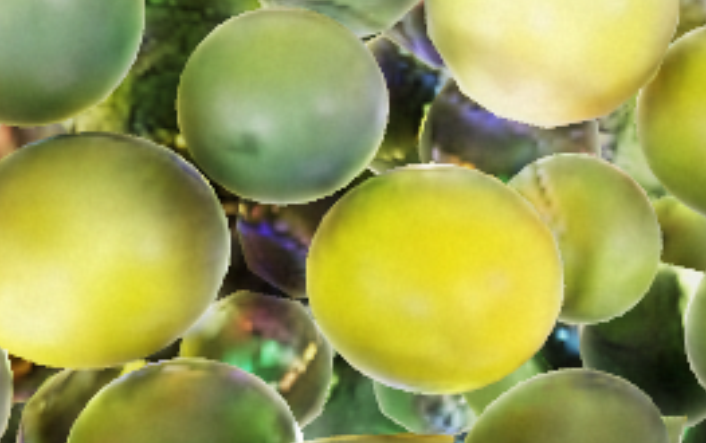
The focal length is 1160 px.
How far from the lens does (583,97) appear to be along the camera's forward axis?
10.8 centimetres

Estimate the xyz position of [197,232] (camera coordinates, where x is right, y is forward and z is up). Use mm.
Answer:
(-14, 108, -1)

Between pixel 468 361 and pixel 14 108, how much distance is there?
1.79 inches

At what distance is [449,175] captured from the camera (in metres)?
0.105

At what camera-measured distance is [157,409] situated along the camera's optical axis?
10.7cm

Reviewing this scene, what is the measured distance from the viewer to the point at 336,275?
10.3 centimetres

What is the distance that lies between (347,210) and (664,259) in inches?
2.39

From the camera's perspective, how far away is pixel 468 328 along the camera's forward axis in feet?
0.327

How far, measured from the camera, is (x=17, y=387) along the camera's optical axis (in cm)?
14.7

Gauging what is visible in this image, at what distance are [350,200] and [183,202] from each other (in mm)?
15

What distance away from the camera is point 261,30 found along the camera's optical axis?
0.347ft

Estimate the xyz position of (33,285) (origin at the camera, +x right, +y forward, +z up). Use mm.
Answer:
(-26, 104, -5)

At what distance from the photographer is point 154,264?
0.105 metres
